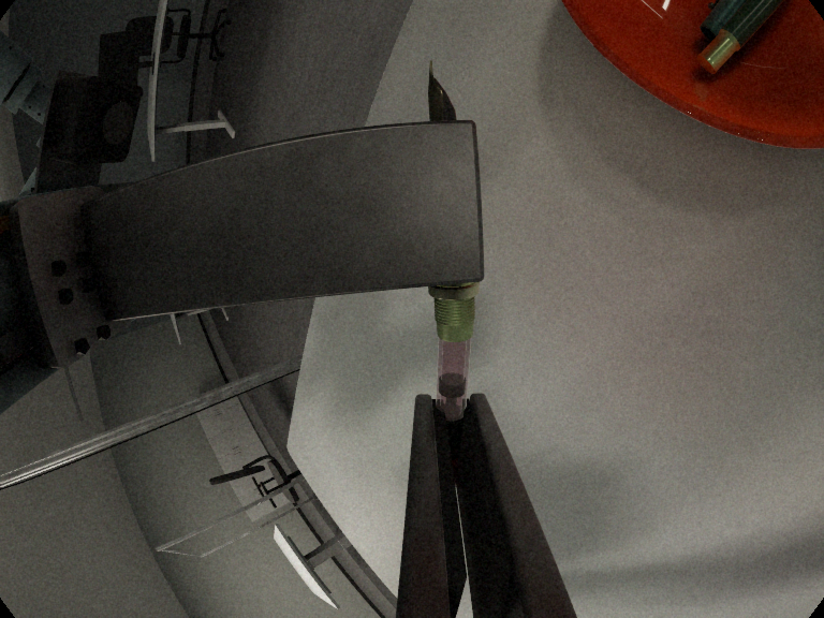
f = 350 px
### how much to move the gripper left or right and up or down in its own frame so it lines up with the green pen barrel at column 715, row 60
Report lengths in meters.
Right: 0.105 m; up: 0.132 m.

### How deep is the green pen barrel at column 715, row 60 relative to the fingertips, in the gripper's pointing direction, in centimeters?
2.0 cm.

